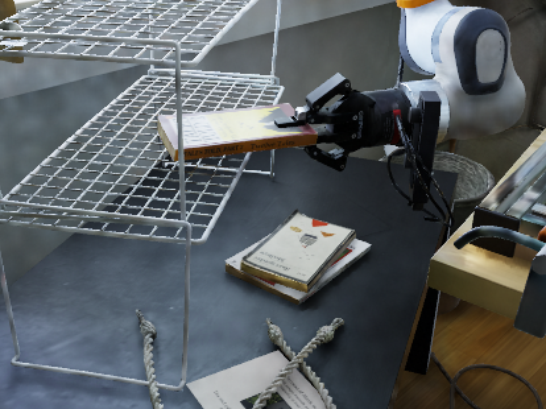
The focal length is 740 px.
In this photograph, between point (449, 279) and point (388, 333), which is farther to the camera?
point (388, 333)

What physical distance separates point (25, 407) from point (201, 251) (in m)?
0.382

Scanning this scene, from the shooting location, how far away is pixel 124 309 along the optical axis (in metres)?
0.987

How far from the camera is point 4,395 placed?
0.834 metres

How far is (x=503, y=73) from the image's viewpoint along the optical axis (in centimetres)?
97.4

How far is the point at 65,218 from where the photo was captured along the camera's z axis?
794mm

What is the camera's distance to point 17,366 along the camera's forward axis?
2.835 feet

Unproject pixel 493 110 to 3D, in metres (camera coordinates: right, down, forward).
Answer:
(0.299, -0.127, 1.000)

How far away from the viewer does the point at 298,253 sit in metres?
1.071

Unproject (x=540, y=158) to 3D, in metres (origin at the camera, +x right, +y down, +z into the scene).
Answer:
(0.249, -0.042, 0.687)

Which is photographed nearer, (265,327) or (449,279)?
(449,279)

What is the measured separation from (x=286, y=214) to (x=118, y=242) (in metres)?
0.283

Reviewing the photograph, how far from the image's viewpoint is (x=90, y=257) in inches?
43.36

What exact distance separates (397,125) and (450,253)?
14.30 inches

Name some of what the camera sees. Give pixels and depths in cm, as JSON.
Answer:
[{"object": "beige book", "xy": [293, 247], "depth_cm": 108.7}]

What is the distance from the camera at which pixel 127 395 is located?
838 millimetres

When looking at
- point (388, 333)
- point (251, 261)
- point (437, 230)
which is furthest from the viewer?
point (437, 230)

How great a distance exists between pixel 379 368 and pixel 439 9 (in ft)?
1.639
